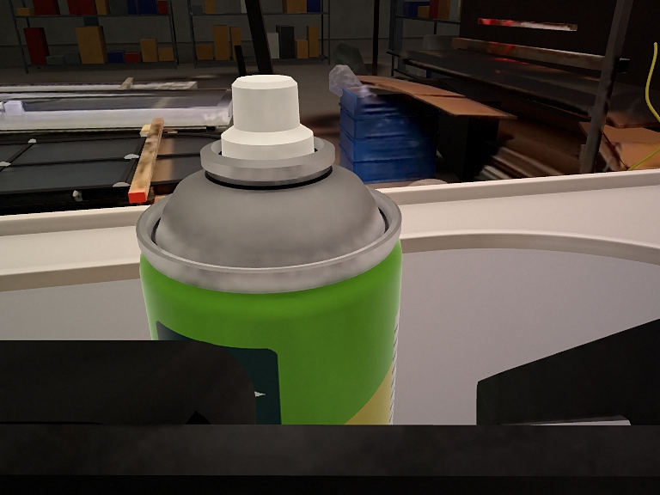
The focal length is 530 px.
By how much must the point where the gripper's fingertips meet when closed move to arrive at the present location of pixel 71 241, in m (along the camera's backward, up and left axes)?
(-0.358, 0.045, 0.225)

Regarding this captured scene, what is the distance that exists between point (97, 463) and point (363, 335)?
0.096 m

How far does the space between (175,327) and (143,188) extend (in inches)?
65.48

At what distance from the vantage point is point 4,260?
1.465ft

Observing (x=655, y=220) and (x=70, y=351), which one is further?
(x=655, y=220)

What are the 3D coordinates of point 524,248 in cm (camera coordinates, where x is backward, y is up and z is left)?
(-47.3, -0.1, -17.5)

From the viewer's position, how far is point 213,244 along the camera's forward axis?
0.107m

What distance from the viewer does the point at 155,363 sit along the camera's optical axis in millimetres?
40

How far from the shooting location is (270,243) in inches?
4.16

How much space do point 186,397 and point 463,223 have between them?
0.504 metres

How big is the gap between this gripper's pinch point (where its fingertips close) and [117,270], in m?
0.337

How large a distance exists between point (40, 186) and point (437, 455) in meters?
2.059

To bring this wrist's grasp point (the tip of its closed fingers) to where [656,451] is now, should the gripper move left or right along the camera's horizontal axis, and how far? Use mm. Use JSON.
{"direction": "right", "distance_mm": 25}

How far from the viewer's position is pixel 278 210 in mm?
108

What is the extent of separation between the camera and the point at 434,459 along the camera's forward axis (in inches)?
0.89

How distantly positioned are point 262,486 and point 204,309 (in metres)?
0.088

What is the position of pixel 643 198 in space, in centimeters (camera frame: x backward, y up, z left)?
(-57.9, 5.4, -34.4)

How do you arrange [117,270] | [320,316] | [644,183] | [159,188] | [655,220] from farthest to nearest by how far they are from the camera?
[159,188], [644,183], [655,220], [117,270], [320,316]

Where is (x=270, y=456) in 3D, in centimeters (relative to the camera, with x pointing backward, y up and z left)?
(-2.3, -0.9, 0.3)

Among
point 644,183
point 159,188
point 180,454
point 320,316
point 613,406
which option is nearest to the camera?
point 180,454

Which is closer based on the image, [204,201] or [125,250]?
[204,201]

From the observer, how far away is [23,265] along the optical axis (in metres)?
0.439

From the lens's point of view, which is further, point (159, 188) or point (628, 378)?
point (159, 188)

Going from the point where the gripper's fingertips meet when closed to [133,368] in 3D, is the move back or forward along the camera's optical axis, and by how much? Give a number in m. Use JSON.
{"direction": "back", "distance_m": 0.084}

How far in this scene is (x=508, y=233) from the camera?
1.539ft

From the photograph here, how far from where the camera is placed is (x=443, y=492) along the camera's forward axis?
0.069ft
